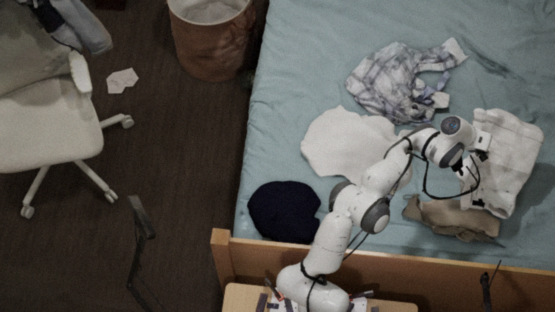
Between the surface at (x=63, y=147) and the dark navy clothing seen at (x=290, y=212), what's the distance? 120 centimeters
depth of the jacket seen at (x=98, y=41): 494 centimeters
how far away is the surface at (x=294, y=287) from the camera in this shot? 383 centimeters
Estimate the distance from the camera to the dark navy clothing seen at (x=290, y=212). 436 centimeters
